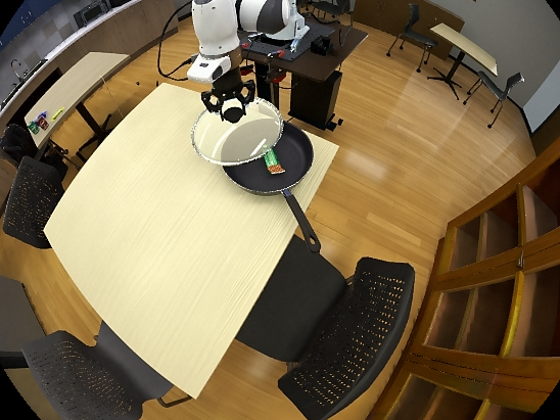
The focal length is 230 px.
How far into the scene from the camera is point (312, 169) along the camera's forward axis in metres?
0.700

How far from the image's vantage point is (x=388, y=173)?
1.534m

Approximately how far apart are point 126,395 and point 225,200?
87.5 cm

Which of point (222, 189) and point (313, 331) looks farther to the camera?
point (313, 331)

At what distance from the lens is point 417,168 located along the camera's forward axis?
1563mm

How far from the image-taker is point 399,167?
156.0 cm

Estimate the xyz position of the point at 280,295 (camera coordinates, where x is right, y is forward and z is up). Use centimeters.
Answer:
(0.1, 82.1, -32.7)

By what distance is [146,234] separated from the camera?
60.8cm

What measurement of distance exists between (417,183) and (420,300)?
870 millimetres

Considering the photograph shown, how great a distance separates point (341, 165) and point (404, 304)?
1.267 m

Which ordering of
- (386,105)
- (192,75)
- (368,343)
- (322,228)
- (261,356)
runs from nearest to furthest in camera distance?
(192,75) → (368,343) → (261,356) → (322,228) → (386,105)

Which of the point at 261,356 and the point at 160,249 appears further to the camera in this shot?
the point at 261,356

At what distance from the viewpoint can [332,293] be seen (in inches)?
32.46

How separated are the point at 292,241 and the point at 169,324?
540 millimetres

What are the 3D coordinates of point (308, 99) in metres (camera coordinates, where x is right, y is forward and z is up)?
(0.189, 1.401, 0.748)

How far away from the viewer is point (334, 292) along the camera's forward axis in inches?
32.44

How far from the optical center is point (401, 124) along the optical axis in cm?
175.7

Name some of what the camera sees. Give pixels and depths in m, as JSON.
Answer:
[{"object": "black chair", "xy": [290, 293], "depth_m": 0.828}, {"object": "black frying pan", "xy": [299, 151], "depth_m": 0.721}]
